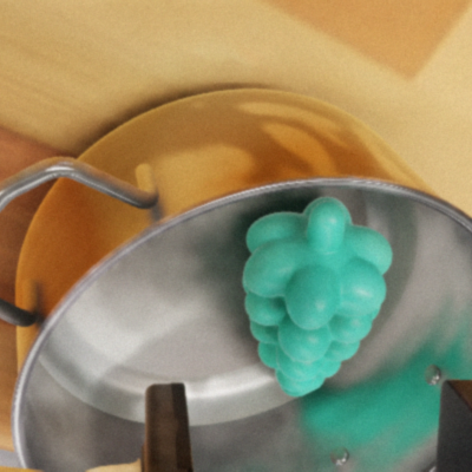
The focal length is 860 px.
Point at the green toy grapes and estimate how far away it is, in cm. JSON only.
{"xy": [338, 268], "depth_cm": 22.7}
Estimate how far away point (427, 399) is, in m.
0.254
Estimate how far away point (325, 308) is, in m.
0.222
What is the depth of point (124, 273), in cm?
25.8
